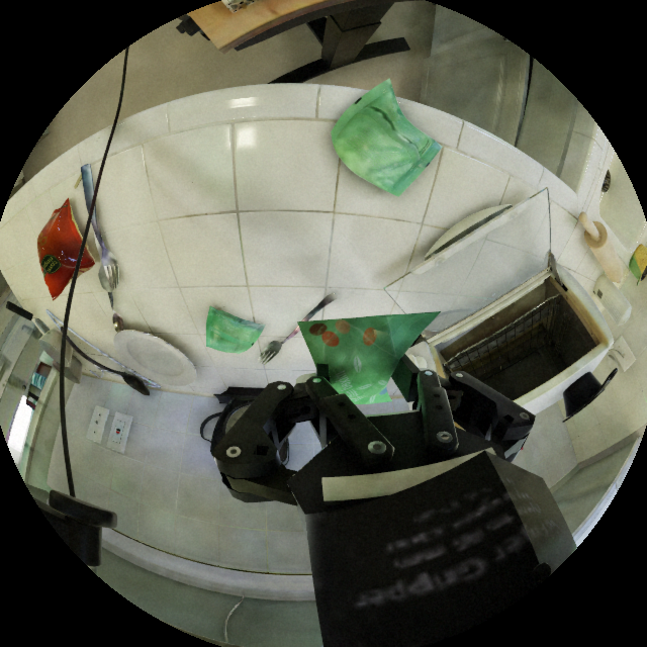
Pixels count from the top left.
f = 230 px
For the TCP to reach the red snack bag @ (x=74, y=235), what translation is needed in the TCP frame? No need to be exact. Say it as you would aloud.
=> thirty-eight centimetres to the left, fifteen centimetres up, seven centimetres forward
